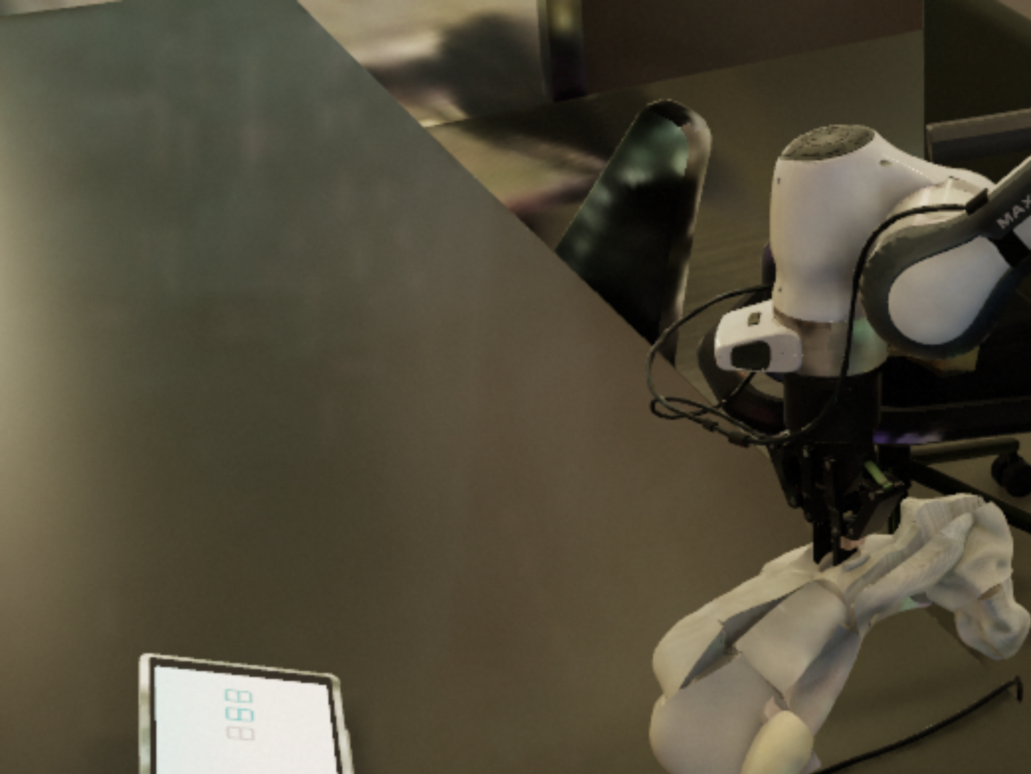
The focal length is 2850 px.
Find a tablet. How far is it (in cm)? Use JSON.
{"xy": [258, 733], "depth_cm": 241.0}
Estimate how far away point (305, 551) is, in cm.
282.2
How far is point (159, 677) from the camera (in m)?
2.451
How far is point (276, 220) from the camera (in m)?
3.596
